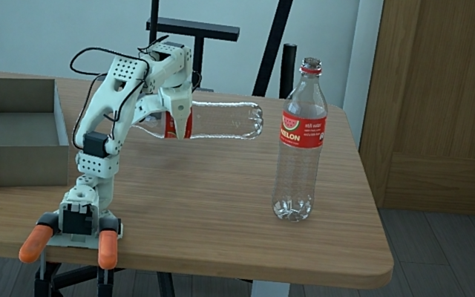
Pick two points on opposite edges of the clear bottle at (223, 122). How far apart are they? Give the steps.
Actual size: about 5.9 cm
Endpoints: (223, 103), (223, 138)
Apparent size = 138 - 103 = 35 px
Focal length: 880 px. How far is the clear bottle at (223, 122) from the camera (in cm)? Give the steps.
Distance = focal length * actual size / apparent size = 880 * 5.9 / 35 = 148.3 cm
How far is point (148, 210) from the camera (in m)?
1.300
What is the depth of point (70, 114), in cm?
162.5
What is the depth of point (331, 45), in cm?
290.7
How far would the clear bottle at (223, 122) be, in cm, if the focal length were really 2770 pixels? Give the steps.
Distance = focal length * actual size / apparent size = 2770 * 5.9 / 35 = 466.9 cm
